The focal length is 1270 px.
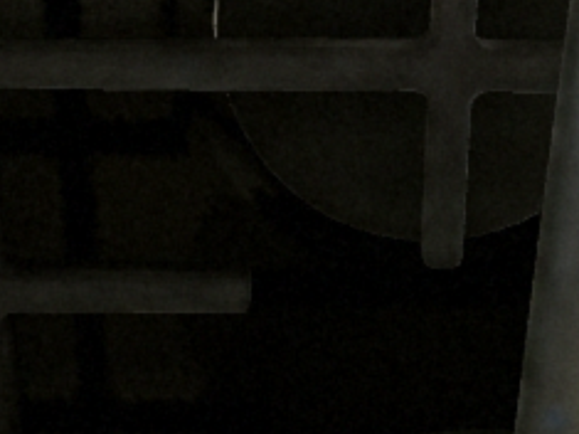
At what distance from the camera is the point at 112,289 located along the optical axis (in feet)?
0.924

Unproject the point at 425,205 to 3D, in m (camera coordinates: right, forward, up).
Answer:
(0.030, 0.277, 0.002)

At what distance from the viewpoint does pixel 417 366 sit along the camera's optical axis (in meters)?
0.359

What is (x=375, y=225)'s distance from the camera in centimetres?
31.3

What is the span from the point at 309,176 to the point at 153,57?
0.059 metres

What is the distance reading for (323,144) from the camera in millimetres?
306

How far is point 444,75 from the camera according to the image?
26.4 cm

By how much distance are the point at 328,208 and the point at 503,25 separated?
0.196 ft

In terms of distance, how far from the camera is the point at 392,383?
1.185 feet

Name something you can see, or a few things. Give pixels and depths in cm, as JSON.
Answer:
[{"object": "black stove grate", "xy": [449, 90], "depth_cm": 26.5}]

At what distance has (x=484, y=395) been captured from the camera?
0.362 m

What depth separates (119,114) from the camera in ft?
1.102

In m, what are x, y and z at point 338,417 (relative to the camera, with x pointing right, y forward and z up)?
(0.014, 0.365, -0.058)
